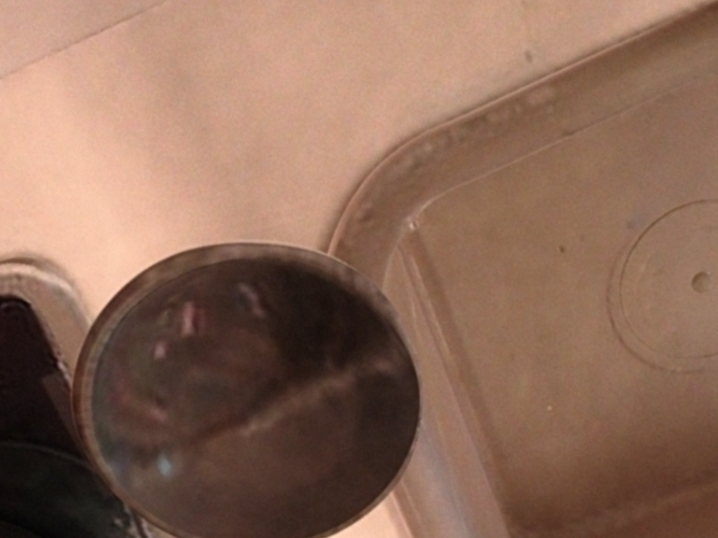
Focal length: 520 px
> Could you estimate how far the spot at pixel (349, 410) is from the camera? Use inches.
2.5 in
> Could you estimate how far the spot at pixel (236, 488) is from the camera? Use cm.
6.3 cm
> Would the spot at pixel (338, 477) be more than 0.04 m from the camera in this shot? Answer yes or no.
Yes
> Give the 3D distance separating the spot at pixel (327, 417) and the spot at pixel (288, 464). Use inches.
0.3 in
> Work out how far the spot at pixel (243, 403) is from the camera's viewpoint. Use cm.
6.7 cm
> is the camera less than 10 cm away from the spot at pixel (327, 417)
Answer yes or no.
Yes
